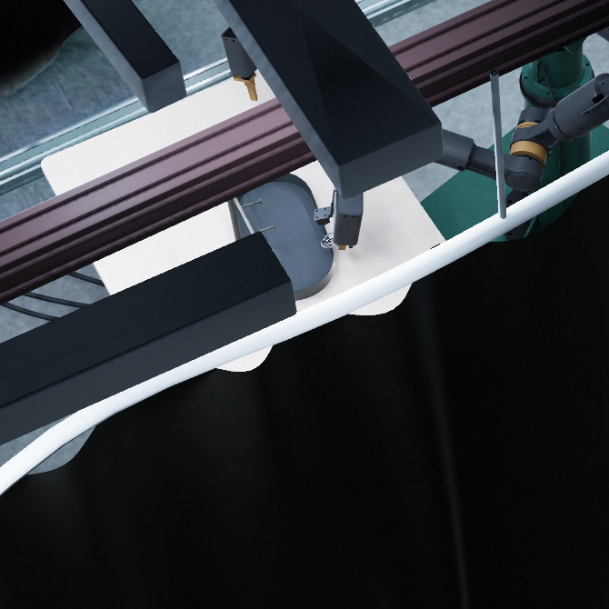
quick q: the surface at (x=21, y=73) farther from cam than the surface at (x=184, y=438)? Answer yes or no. yes
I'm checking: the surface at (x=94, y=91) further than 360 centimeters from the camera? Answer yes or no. yes
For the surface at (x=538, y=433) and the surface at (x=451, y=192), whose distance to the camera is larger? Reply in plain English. That would be the surface at (x=451, y=192).
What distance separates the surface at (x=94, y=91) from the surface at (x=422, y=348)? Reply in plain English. About 314 centimeters, straight-line.
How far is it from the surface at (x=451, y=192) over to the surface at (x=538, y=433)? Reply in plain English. About 220 centimeters.
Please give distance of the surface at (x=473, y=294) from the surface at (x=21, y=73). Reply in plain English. Roughly 316 centimeters.
